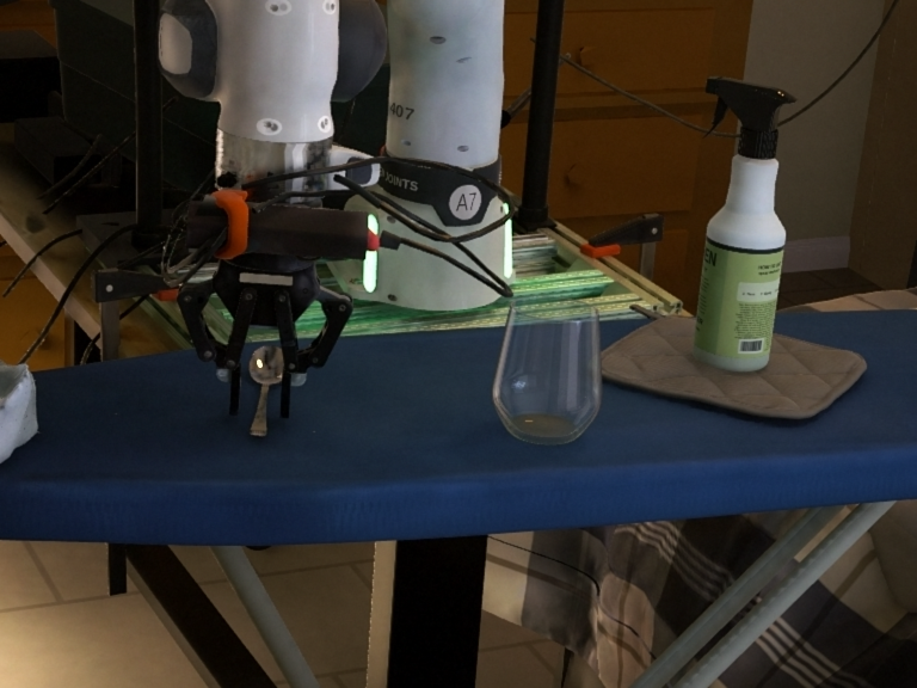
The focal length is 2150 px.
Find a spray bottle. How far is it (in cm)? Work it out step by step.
Position in the image: (746, 314)
Edge pixels: (727, 370), (756, 159)
Size in pixels = √((756 - 727)² + (370 - 159)²) = 213 px
True size ≈ 18.6 cm
Depth = focal length × true size / size in pixels = 2150 × 18.6 / 213 = 187.7 cm
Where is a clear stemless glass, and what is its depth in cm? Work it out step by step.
Position in the image: (545, 332)
Edge pixels: (546, 296), (546, 444)
Size in pixels = 444 - 296 = 148 px
True size ≈ 12.2 cm
Depth = focal length × true size / size in pixels = 2150 × 12.2 / 148 = 177.2 cm
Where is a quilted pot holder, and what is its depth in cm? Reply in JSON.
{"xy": [800, 375], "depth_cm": 188.1}
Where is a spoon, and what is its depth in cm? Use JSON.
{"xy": [269, 372], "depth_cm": 179.8}
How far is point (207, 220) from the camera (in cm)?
155.2
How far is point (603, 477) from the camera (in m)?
1.655
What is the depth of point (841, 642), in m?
2.165
